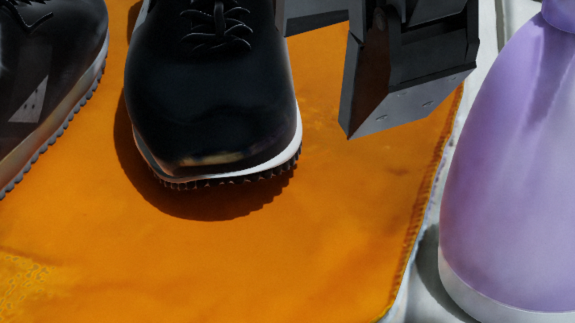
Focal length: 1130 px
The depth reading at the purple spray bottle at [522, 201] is 46.4 cm.
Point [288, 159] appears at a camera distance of 56.3 cm.
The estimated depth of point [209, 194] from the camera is 57.6 cm.
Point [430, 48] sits 29.0 cm from the camera.
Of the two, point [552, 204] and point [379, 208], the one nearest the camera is point [552, 204].
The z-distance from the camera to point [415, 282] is 53.2 cm.
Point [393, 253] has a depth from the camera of 54.3 cm.
